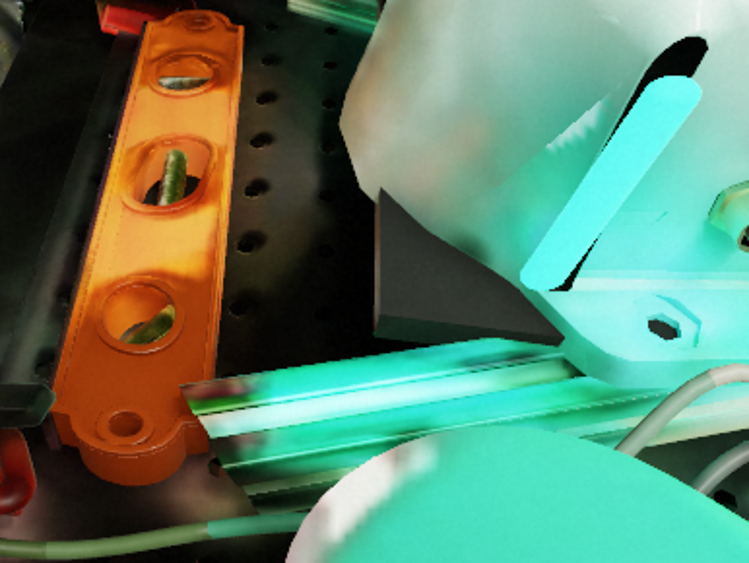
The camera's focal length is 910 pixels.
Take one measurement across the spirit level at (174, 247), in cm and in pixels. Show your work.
Real size ≈ 4.0 cm
Endpoints: (85, 240), (224, 252)
Size in the image = √((224 − 85)² + (252 − 240)²) = 140 px
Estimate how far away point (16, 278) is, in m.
0.289
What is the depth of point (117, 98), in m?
0.339
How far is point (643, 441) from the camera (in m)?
0.176
